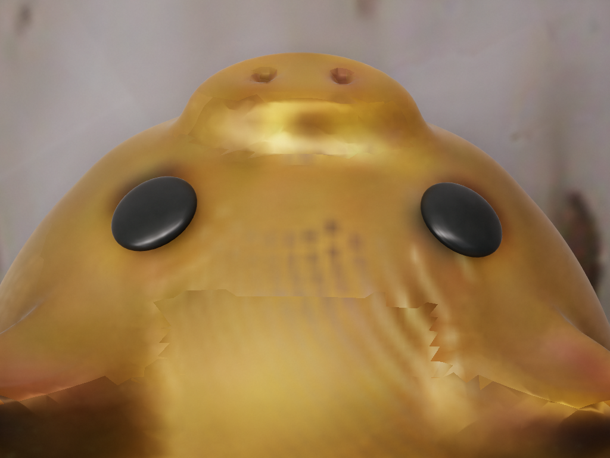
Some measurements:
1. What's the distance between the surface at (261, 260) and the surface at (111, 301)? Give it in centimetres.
2.1 centimetres.
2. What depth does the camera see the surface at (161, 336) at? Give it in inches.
3.5 inches.
